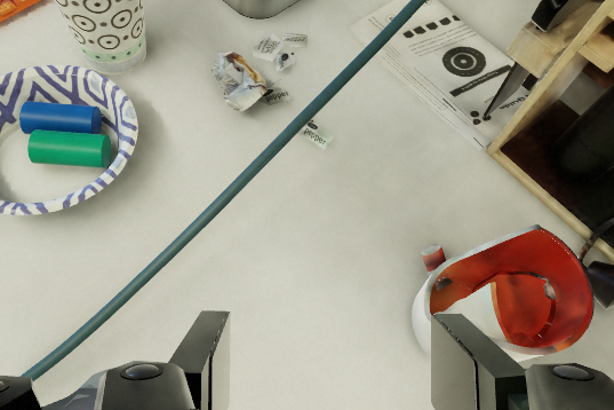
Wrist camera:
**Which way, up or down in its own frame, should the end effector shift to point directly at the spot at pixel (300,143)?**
up

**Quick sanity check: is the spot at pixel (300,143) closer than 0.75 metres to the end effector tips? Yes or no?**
yes

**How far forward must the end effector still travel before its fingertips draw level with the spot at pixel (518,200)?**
~0.366 metres

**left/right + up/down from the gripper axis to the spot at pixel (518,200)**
0.203 metres to the right, 0.021 metres up

